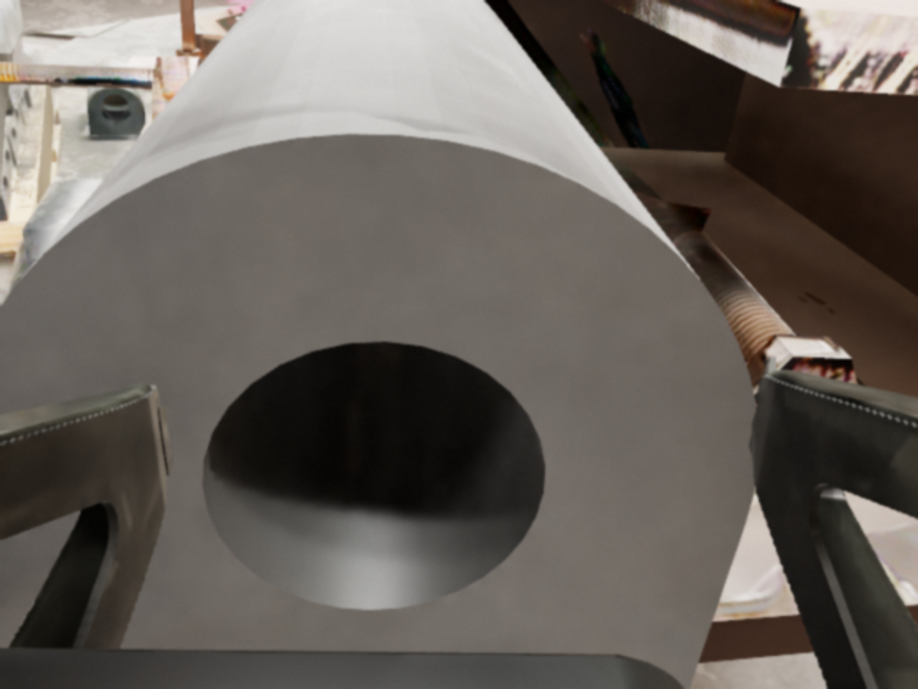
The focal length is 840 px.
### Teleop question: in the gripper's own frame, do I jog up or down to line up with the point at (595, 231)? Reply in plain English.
In the tool frame, pointing straight at the point at (595, 231) requires the gripper to move up.

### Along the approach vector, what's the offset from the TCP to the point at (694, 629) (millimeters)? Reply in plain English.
Only counting the approach direction, the point at (694, 629) is forward of the fingertip plane by 62 millimeters.

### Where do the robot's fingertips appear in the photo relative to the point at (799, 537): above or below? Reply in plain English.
In the photo, the robot's fingertips are above the point at (799, 537).

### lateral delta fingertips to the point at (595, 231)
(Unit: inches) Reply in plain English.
The lateral shift required before the jaws line up with the point at (595, 231) is 1.0 inches right.

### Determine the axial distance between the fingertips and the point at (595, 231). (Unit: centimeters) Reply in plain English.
To be level with the point at (595, 231), the gripper must still advance 5.0 centimeters.

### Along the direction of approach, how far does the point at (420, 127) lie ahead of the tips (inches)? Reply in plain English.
For the fingertips to be even with the point at (420, 127), the arm must advance 2.1 inches.

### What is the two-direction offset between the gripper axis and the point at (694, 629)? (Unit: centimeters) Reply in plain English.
In the tool frame, pointing the fingers straight at the point at (694, 629) calls for a shift of 5.8 centimeters right and 9.6 centimeters down.

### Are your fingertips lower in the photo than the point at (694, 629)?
No.

